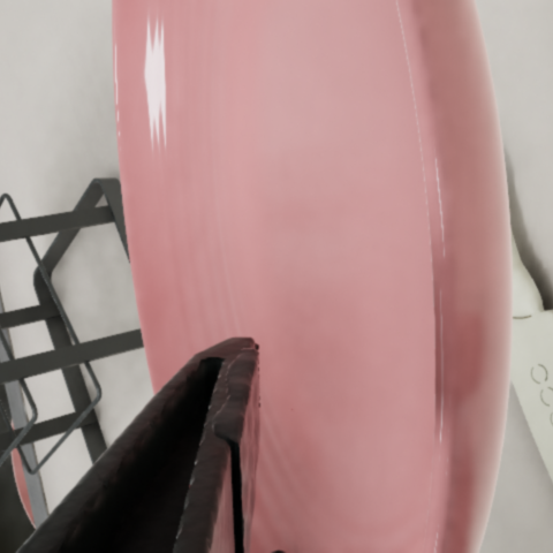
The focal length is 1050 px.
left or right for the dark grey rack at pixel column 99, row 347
left
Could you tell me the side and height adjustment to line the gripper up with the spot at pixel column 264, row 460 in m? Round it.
0.03 left / 0.07 down
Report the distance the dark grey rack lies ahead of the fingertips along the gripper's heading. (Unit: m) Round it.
0.38
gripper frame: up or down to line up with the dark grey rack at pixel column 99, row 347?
down
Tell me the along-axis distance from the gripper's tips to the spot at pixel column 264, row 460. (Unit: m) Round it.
0.10
